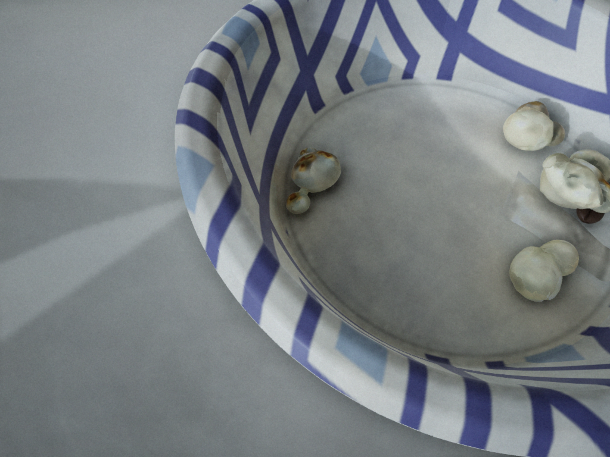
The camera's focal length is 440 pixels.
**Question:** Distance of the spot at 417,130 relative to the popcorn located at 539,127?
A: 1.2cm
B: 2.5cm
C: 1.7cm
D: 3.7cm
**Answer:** D

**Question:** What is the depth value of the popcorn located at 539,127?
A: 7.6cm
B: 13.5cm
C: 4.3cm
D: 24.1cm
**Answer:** B

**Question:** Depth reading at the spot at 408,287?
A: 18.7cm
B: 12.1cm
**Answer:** B

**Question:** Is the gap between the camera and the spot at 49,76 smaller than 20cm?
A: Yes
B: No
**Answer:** A

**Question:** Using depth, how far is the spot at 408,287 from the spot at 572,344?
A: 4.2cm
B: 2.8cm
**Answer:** A

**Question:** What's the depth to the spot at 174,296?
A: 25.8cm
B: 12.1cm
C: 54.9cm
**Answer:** B

